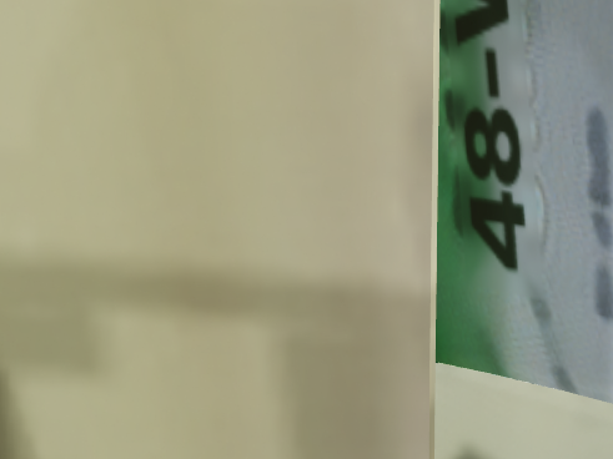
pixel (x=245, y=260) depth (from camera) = 0.15 meters
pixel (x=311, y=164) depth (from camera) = 0.14 meters
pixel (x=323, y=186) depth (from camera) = 0.14 meters
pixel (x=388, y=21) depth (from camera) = 0.14 meters
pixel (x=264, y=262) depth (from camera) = 0.15 meters
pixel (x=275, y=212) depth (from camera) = 0.14 meters
